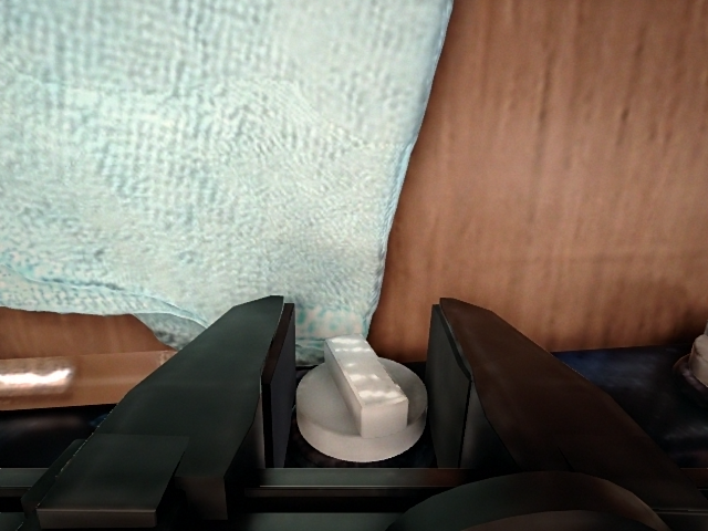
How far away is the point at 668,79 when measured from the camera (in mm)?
97

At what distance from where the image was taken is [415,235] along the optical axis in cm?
10.4

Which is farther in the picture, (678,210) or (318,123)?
(678,210)

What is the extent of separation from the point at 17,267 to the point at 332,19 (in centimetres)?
7.9

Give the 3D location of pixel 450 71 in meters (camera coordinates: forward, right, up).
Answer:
(0.092, 0.021, 0.041)

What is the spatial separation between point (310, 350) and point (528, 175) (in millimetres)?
67

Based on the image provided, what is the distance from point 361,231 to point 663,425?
75mm

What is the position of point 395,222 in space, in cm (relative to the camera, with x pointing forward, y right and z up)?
(10.2, 1.0, 1.0)

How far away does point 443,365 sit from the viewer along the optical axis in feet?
0.244

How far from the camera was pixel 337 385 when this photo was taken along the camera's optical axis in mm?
88

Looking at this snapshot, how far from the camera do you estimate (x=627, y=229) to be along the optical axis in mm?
109

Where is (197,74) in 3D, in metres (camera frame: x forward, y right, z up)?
(0.079, -0.028, 0.035)

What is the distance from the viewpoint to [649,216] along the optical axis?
10.8 cm

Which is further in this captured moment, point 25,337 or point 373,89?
point 25,337

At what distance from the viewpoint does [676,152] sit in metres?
0.103

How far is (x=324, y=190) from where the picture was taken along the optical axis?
88mm

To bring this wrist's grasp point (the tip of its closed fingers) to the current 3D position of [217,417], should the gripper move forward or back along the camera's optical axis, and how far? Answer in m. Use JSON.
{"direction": "back", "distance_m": 0.039}

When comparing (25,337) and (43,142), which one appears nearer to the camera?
(43,142)

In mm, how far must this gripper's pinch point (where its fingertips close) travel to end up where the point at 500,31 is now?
72

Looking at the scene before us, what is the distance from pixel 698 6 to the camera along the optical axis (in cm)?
9.2

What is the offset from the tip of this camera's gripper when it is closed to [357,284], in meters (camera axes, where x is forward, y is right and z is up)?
(0.006, -0.001, 0.013)

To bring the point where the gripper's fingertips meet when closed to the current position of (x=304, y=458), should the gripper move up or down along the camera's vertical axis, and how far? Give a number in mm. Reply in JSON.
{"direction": "down", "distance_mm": 18}

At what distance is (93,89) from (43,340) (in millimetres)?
62

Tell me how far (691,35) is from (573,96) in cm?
2.8
